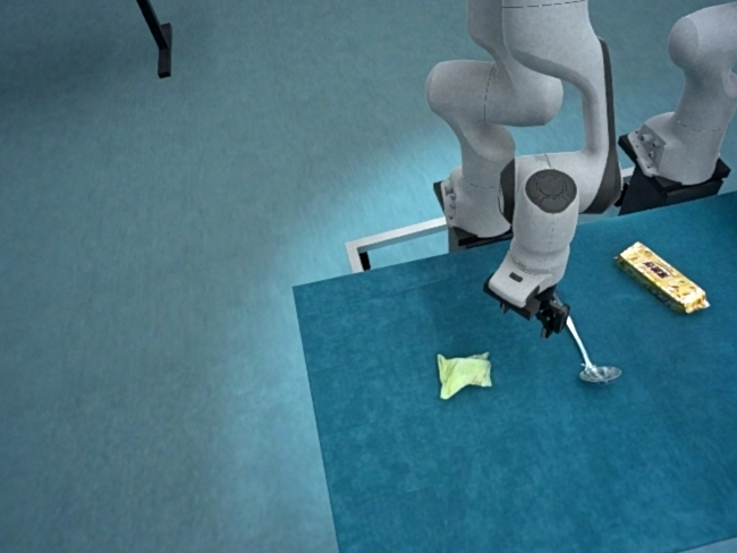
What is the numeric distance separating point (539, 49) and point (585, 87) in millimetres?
92

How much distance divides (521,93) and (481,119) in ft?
0.302

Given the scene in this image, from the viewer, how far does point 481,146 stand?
3.454ft

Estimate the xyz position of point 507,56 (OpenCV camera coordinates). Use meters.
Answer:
(0.238, -0.375, 0.898)

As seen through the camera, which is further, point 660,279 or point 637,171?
point 637,171

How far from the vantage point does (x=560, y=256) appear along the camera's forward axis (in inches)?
31.05

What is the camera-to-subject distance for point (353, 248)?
203.4 cm

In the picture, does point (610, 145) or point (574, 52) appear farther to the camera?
point (610, 145)

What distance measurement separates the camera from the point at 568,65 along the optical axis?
2.329 feet

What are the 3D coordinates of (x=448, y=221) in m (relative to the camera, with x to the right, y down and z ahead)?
(0.192, -0.131, 1.258)

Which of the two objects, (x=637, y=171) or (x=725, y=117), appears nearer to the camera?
(x=725, y=117)

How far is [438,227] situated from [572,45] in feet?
4.471

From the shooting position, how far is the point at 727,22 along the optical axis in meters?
0.967

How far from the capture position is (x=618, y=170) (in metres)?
0.784

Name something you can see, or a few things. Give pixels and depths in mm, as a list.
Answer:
- silver ladle [596, 377]: 998 mm
- snack packet [655, 270]: 1081 mm

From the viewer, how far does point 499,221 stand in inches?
47.31

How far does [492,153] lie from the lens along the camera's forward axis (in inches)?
41.68

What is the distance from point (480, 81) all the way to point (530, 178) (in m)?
0.310
